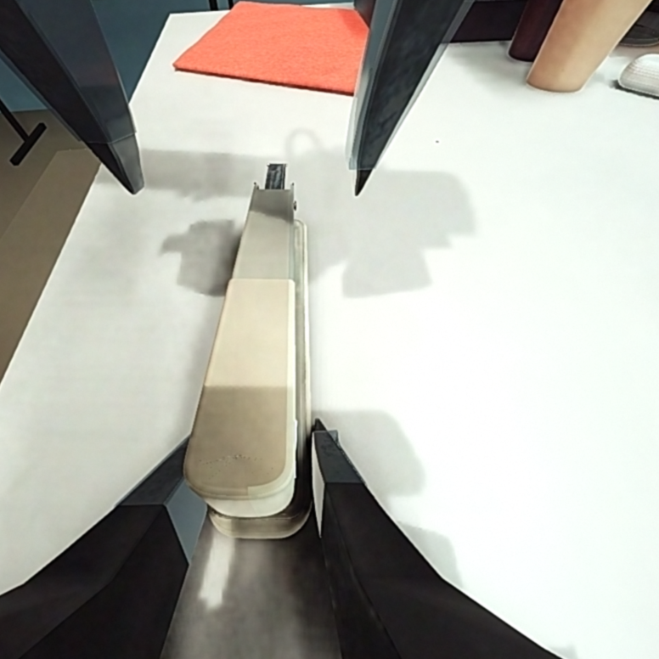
Comparing how far point (x=485, y=189) and the coral towel at (x=255, y=31) are from the camera, the farther is the coral towel at (x=255, y=31).
The z-distance from the camera to the beige stapler at (x=258, y=335) is 7 cm.
Looking through the camera, point (x=211, y=216) is about 17 cm away.
The depth at the white case at (x=644, y=77) is 32 cm.
The depth at point (x=84, y=393) is 10 cm.
